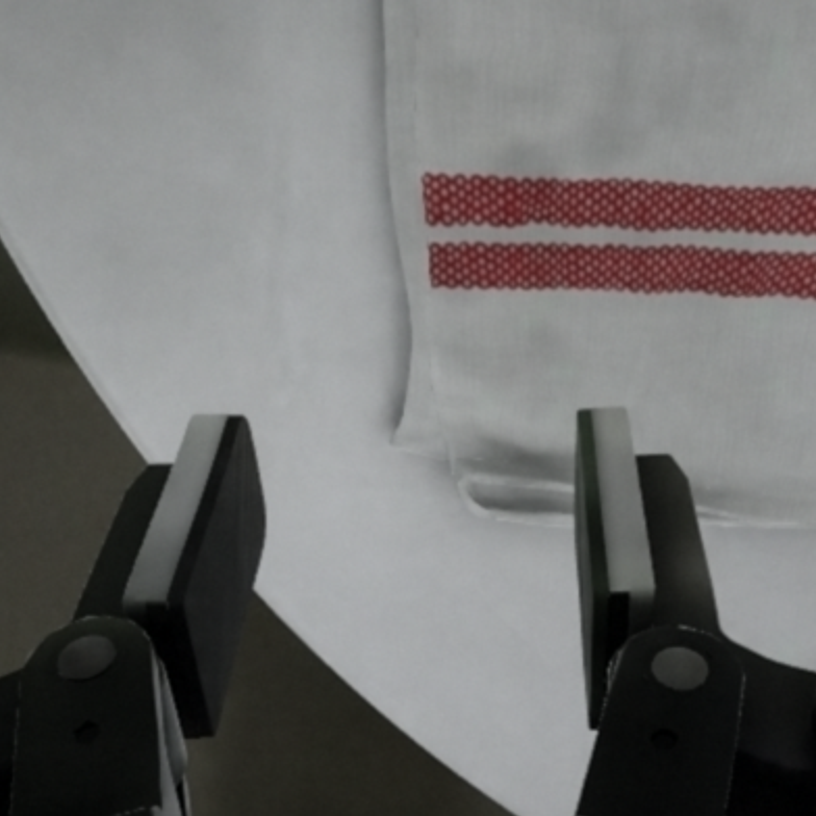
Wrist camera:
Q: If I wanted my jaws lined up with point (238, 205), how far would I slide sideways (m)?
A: 0.045 m to the left
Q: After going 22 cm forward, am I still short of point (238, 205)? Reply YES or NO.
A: NO
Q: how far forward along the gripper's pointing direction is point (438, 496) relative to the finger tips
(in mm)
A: about 90 mm
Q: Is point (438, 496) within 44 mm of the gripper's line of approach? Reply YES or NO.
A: NO
